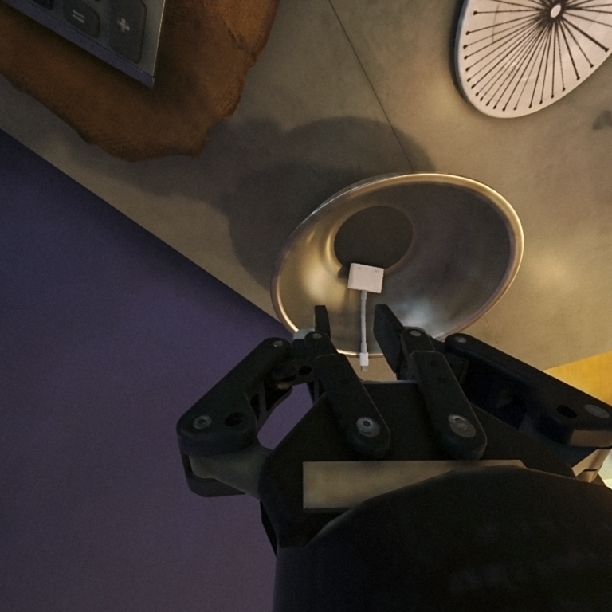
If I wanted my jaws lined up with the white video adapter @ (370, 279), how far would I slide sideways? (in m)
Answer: It comes to 0.044 m right.
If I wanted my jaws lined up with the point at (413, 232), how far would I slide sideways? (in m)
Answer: It comes to 0.081 m right.
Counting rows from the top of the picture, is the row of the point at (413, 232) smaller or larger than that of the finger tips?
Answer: The row number is smaller for the point at (413, 232).
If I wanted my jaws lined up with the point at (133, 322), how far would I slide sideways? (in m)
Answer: It comes to 0.169 m left.
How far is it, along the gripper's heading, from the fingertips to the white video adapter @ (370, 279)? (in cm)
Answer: 11.9 cm from the fingertips.
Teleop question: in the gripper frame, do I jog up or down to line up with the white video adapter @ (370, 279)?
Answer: It's down.
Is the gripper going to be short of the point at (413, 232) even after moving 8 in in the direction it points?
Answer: no
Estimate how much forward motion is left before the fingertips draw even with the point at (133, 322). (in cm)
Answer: Approx. 4.7 cm.
